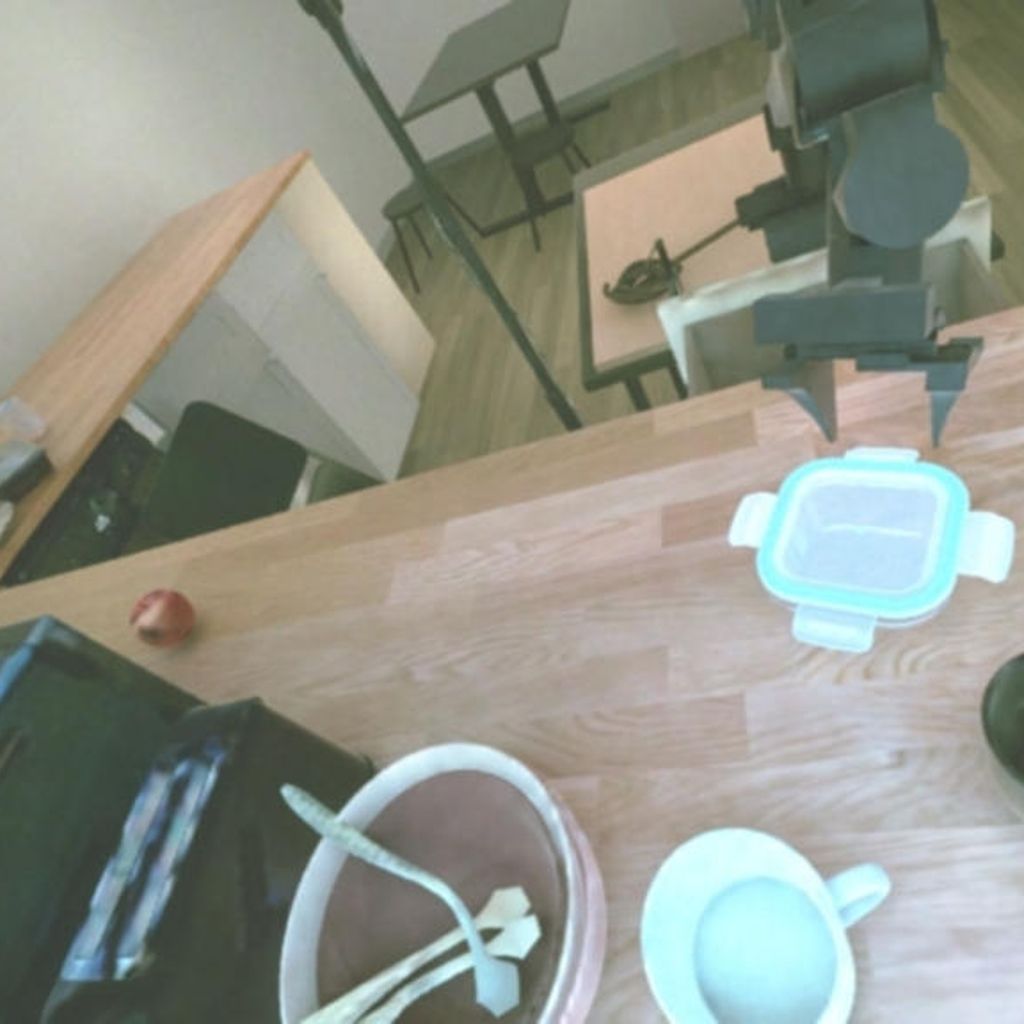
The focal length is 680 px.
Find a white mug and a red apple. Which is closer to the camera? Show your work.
White mug: at (699, 925), depth ≈ 41.8 cm
Red apple: at (171, 610), depth ≈ 80.2 cm
Depths: 41.8 < 80.2
Closer to the camera: white mug
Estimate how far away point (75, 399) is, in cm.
164.4
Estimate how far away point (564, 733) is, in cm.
54.7
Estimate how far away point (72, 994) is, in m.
0.397
